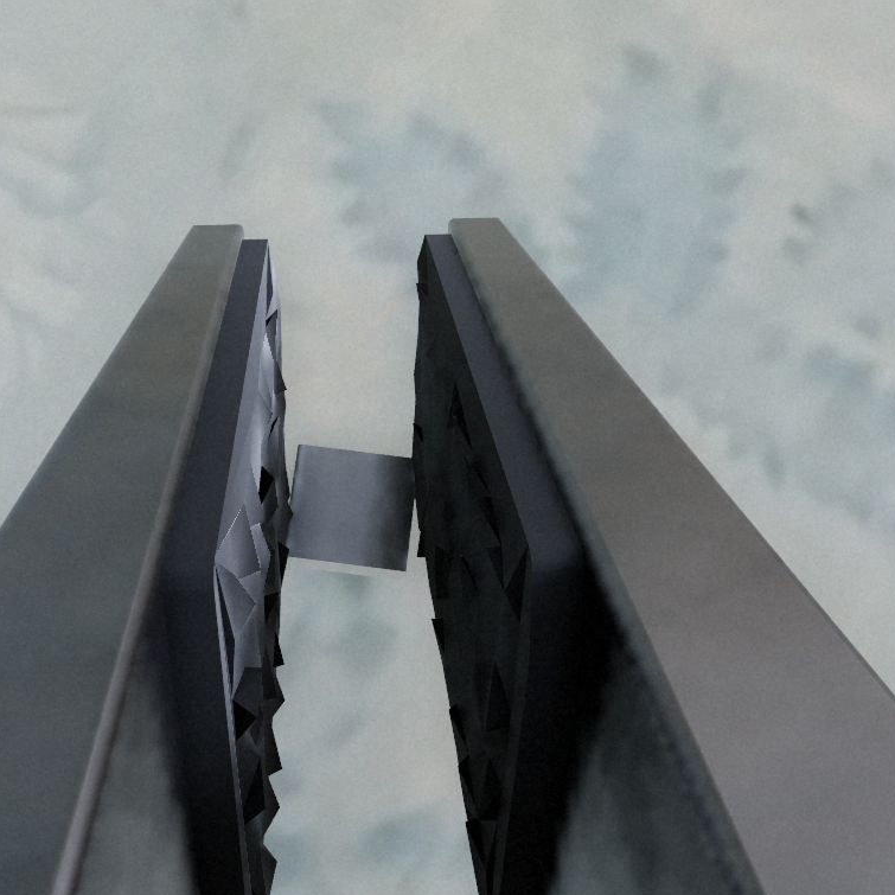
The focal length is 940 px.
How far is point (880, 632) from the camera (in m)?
0.114
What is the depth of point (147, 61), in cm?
13.2
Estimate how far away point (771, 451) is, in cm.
11.9
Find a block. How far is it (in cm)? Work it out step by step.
Pixel: (333, 500)
Edges: (343, 572), (358, 451)
Size in the image = √((358 - 343)² + (572 - 451)²) = 122 px
Actual size ≈ 1.0 cm
Distance from the camera = focal length × actual size / size in the image = 940 × 1.0 / 122 = 7.7 cm
